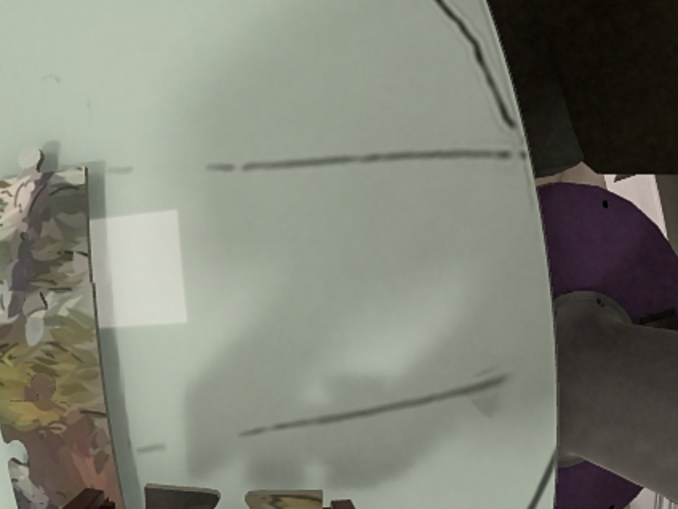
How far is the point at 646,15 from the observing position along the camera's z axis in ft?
0.95

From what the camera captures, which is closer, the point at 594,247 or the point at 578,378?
the point at 578,378

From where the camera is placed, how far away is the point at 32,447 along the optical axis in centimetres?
8.7

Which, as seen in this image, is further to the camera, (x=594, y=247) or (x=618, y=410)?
(x=594, y=247)

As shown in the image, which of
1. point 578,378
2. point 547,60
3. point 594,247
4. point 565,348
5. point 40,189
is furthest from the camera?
point 594,247

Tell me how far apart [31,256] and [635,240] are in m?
0.74

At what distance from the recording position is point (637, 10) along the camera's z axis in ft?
0.97

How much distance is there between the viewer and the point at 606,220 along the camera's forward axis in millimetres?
606

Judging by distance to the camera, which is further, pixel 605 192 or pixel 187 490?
pixel 605 192

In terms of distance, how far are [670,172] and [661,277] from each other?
0.36 metres

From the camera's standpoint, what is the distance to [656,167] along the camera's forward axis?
353mm

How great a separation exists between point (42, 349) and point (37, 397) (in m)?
0.01

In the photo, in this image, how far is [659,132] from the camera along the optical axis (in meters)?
0.32

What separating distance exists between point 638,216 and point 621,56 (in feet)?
1.23

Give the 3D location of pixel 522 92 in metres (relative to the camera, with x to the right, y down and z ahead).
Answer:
(0.181, -0.153, 0.405)

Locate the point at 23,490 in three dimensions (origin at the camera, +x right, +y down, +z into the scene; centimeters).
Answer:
(-7.7, 6.2, 8.6)

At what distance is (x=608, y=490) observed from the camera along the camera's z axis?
23.04 inches

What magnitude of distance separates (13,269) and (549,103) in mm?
454

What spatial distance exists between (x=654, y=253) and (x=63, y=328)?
77.0 cm

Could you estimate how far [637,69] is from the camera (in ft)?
1.05

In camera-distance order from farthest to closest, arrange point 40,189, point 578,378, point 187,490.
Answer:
point 578,378 > point 40,189 > point 187,490

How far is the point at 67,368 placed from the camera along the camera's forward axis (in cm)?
9.0

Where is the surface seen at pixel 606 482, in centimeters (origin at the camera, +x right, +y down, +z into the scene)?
(43.2, 35.6, 58.5)
